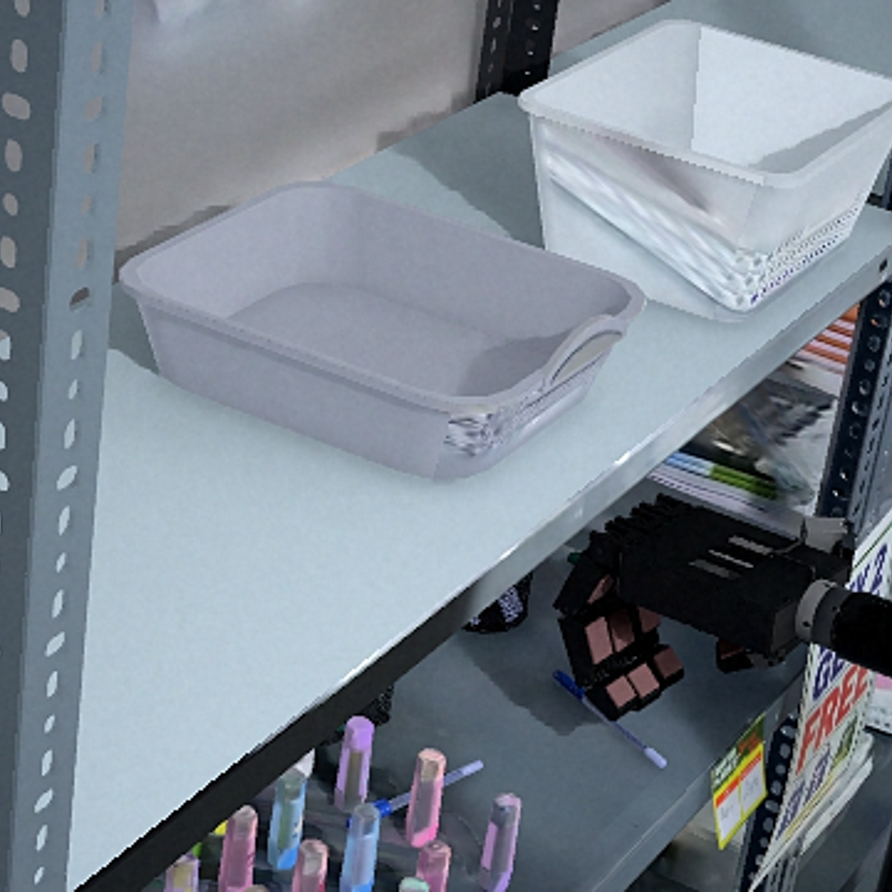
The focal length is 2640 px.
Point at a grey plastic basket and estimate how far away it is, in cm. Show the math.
Pixel: (387, 385)
Endpoints: (143, 251), (584, 398)
Size in pixels = √((584 - 143)² + (398 - 251)²) = 465 px
Physical size ≈ 29.4 cm
Distance from the camera = focal length × physical size / size in pixels = 2640 × 29.4 / 465 = 166.9 cm
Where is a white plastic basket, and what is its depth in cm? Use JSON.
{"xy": [759, 144], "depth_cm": 202.4}
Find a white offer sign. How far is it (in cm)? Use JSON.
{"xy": [848, 687], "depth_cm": 227.7}
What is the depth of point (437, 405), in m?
1.533
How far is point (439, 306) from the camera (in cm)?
178.5
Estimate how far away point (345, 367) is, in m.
1.556
